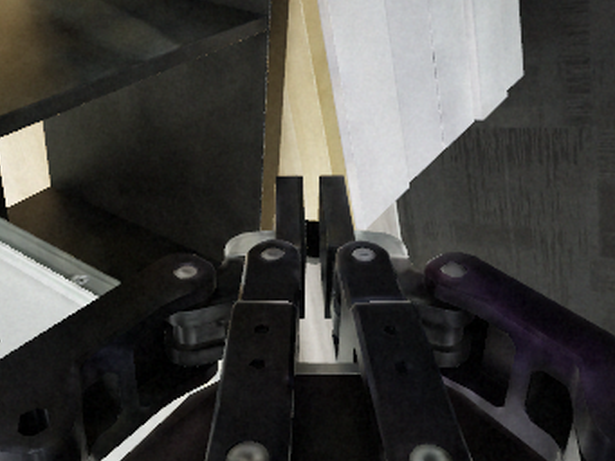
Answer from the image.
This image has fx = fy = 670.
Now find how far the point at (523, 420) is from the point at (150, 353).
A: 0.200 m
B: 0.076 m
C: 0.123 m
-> B
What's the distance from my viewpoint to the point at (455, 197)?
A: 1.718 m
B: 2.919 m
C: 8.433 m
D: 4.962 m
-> A
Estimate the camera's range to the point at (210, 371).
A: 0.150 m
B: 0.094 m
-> A
